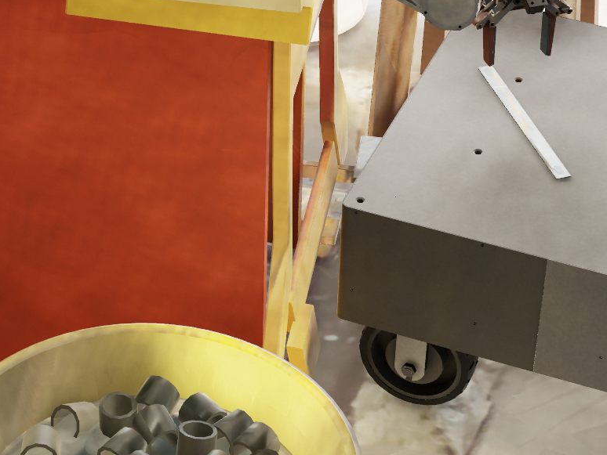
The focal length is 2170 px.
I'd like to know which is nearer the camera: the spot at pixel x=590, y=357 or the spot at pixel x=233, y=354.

the spot at pixel x=233, y=354

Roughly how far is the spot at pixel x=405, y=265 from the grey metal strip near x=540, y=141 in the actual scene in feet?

0.9 feet

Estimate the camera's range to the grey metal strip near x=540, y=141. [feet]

9.6 feet

